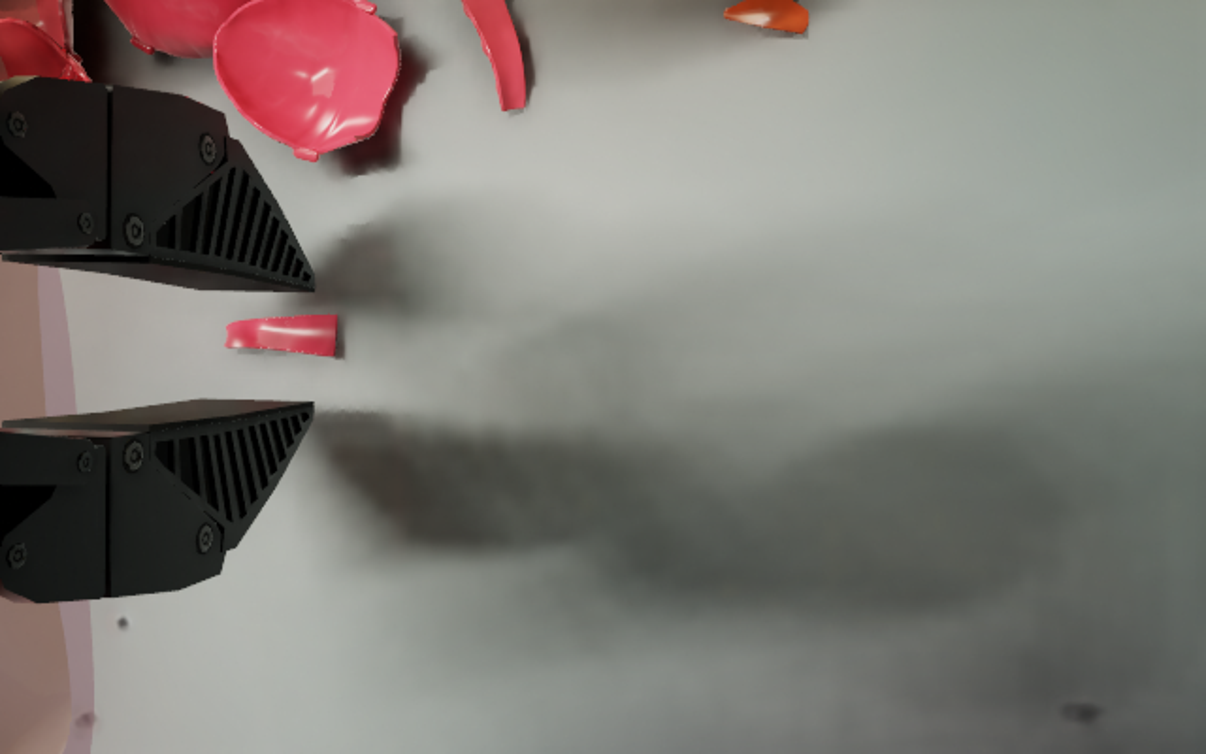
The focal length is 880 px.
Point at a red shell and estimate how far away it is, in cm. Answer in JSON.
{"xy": [321, 66], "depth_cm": 22.1}
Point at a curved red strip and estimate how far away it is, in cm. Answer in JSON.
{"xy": [500, 44], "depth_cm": 20.5}
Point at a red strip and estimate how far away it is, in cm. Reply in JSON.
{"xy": [321, 327], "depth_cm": 22.1}
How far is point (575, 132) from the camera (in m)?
0.209
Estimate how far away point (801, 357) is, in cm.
19.8
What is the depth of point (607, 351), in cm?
20.8
